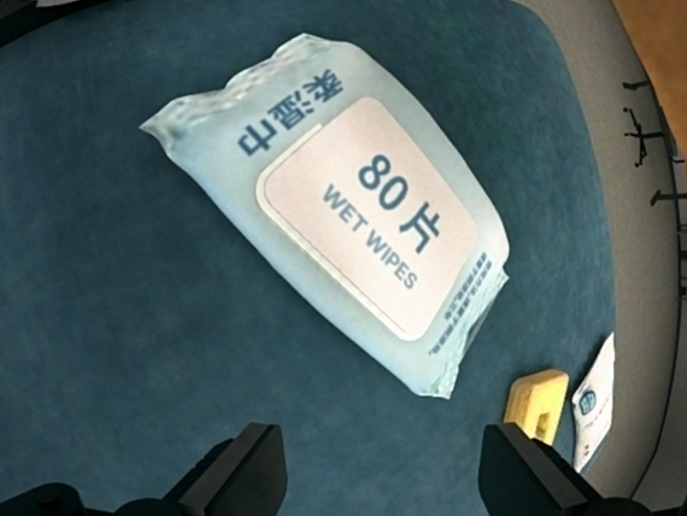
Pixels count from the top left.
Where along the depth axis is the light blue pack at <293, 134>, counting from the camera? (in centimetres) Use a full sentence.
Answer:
The scene depth at the light blue pack at <293, 134> is 11.7 cm.
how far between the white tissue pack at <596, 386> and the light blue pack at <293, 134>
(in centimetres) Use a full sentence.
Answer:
The estimated distance from the light blue pack at <293, 134> to the white tissue pack at <596, 386> is 41.5 cm.
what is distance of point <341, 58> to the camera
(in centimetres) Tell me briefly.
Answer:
The scene depth at point <341, 58> is 12.8 cm.
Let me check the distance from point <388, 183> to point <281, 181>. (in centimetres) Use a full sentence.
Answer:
The direct distance between point <388, 183> and point <281, 181> works out to 4.6 cm.
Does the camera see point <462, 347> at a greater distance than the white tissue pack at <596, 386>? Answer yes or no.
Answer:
No.
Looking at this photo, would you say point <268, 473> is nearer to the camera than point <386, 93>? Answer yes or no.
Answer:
Yes.
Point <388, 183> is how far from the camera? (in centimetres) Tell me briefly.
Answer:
The camera is separated from point <388, 183> by 13.2 cm.
